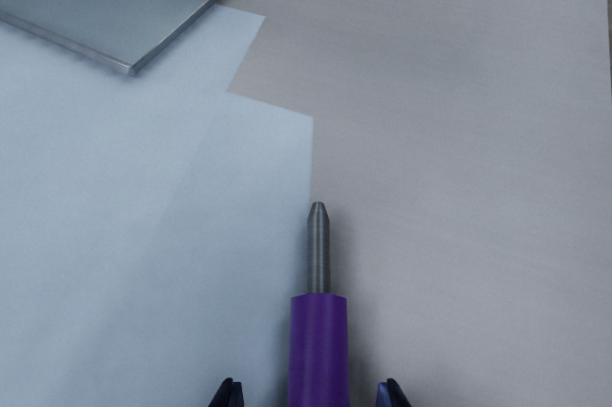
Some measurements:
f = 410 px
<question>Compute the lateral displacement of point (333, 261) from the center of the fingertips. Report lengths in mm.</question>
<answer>right 7</answer>
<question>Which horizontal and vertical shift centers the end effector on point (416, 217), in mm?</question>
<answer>right 35; up 17</answer>
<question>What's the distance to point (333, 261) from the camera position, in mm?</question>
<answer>127</answer>
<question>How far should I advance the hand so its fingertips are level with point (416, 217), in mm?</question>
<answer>51</answer>
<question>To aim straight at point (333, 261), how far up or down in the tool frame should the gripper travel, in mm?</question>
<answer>up 9</answer>
